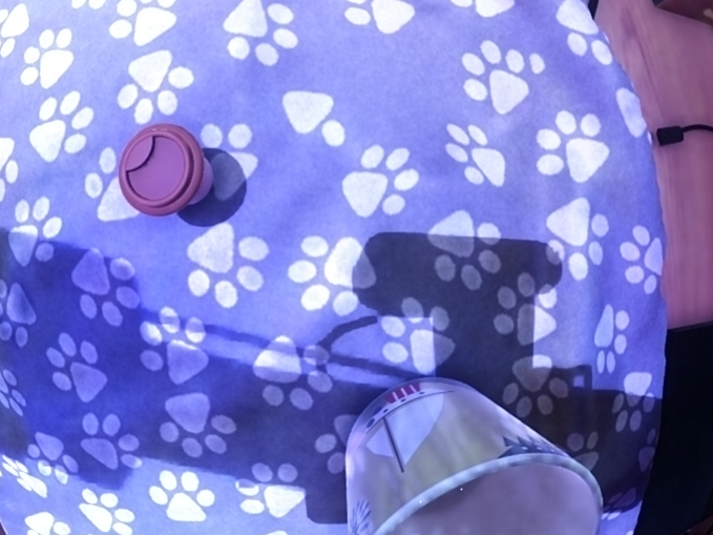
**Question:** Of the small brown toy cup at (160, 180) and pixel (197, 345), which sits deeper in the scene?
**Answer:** Pixel (197, 345) is the more distant one.

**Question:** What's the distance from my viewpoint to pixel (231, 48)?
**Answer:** The camera is 15.9 cm from pixel (231, 48).

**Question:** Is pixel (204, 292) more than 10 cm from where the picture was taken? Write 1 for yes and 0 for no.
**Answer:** 1

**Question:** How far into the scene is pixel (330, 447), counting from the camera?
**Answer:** The depth is 18.2 cm.

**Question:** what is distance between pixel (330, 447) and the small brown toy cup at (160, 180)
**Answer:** About 13.9 cm, straight-line.

